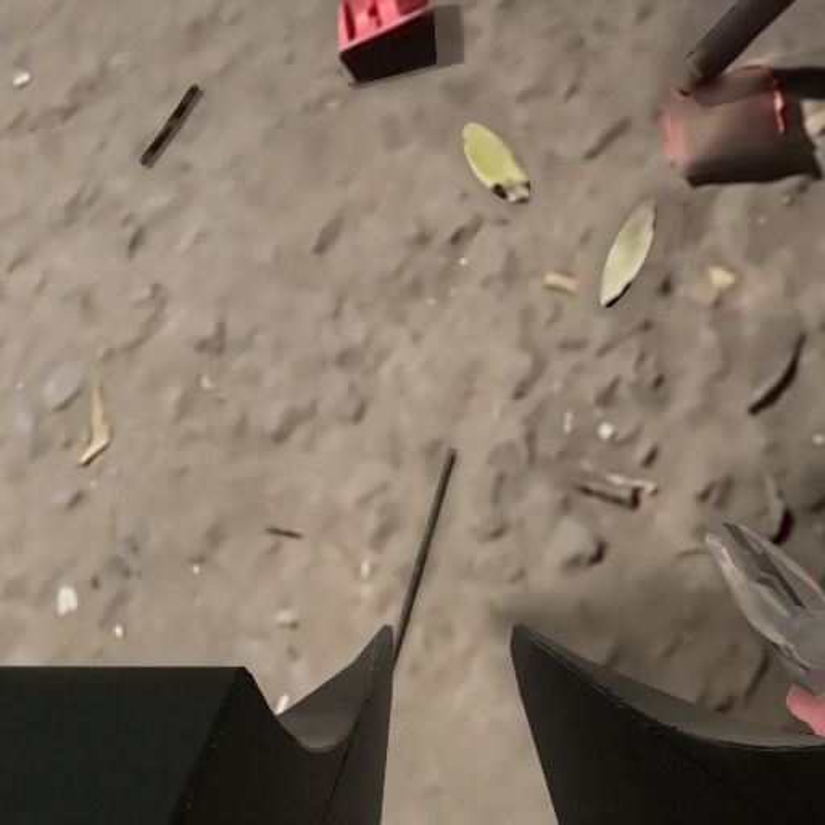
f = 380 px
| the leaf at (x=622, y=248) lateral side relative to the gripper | Right. |
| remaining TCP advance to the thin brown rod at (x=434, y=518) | 7 centimetres. |
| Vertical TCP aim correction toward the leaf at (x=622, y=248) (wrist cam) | Up. |
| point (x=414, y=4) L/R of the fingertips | Left. |
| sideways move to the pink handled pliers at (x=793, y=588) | 15 centimetres to the right. |
